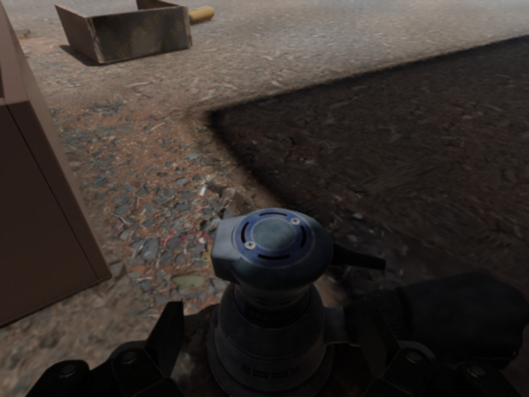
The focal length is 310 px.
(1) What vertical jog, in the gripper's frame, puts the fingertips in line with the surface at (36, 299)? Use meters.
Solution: The up/down offset of the surface at (36, 299) from the tool axis, in the gripper frame, is 0.078 meters down.
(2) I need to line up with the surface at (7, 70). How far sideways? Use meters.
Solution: About 0.235 meters to the left, I think.
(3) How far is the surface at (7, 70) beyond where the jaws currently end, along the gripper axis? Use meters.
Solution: 0.143 meters.
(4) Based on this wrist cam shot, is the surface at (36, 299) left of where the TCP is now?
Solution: yes
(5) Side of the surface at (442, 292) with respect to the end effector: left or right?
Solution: From what I can see, right.
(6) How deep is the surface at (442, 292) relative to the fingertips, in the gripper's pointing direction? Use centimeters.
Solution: 8.6 centimeters or so.
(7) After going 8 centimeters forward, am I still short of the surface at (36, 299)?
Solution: yes
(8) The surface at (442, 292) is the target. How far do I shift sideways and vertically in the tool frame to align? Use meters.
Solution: It's 0.147 meters to the right and 0.040 meters down.
